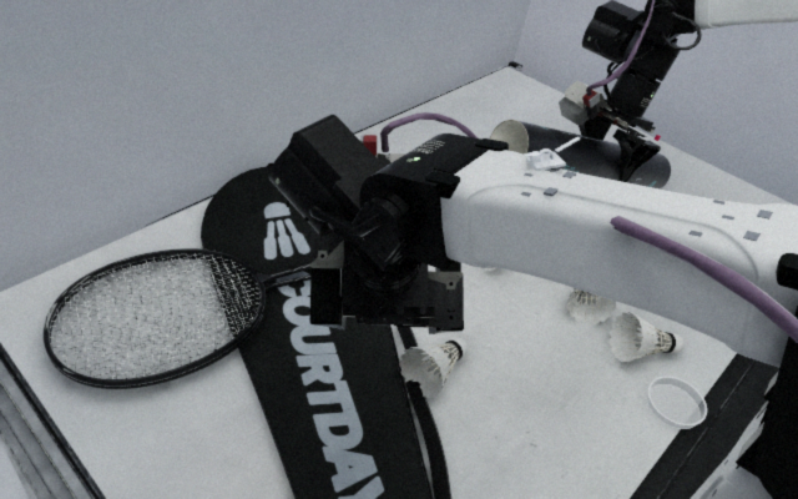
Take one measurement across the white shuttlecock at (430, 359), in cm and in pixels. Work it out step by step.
Physical size ≈ 5.3 cm
Opposite edges: (411, 346), (450, 372)
Apparent size = √((450 − 411)² + (372 − 346)²) = 47 px
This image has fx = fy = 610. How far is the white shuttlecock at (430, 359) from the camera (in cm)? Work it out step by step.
Depth = focal length × physical size ÷ apparent size = 610 × 5.3 ÷ 47 = 68.8 cm
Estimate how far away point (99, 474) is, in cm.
62.1
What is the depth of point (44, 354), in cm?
71.9
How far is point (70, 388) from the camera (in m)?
0.690
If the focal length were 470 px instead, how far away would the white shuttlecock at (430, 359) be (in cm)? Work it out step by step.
Depth = focal length × physical size ÷ apparent size = 470 × 5.3 ÷ 47 = 53.0 cm
